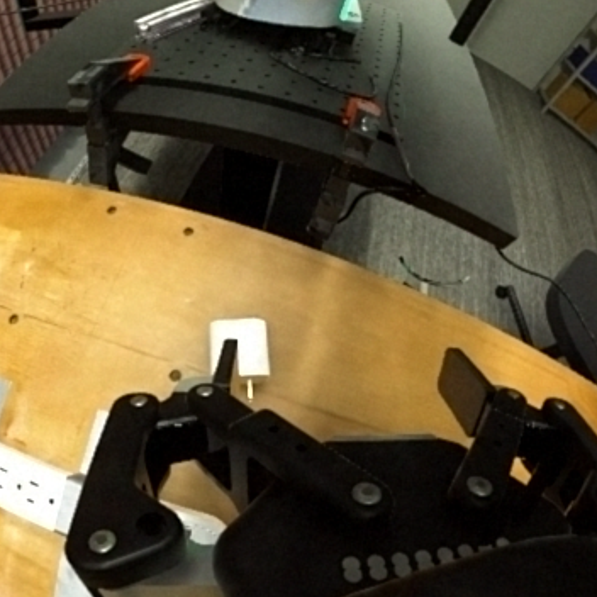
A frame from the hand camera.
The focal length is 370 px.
Now find how far point x=494, y=265 is from point x=460, y=368.
[1] 2.427m
[2] 1.560m
Answer: 2
If I'm looking through this camera, how far away is point x=406, y=209?
[1] 0.775m
[2] 1.474m
[3] 2.801m
Answer: 2
what is distance of point x=460, y=368 to the camera
[1] 0.297m
[2] 0.138m
Answer: 2
ok so point x=94, y=11 and point x=65, y=163, which one is further away from the camera in this shot
[1] point x=94, y=11
[2] point x=65, y=163
Answer: 2
